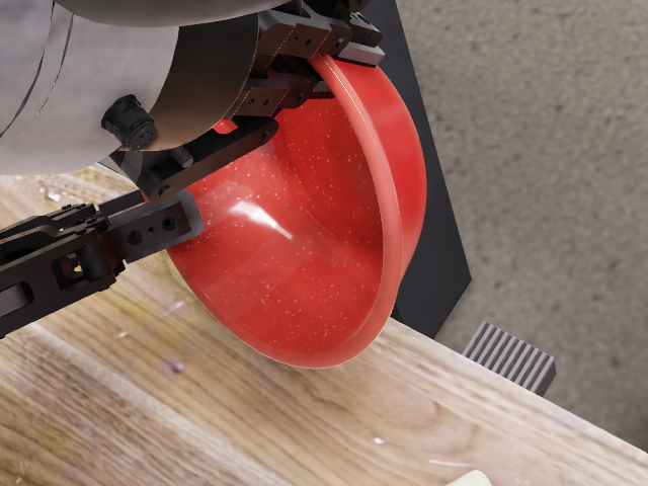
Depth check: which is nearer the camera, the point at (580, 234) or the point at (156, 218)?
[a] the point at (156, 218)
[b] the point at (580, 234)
[a] the point at (156, 218)
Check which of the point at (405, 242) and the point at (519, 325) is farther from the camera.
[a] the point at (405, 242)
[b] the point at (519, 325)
[b] the point at (519, 325)
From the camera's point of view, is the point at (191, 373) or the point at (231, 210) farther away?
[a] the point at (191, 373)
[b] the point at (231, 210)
[a] the point at (191, 373)
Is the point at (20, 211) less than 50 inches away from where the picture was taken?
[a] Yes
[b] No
[a] Yes
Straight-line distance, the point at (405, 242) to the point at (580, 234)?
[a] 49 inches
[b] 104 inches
[a] 49 inches
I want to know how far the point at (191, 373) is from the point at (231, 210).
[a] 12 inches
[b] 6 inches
[b] 6 inches
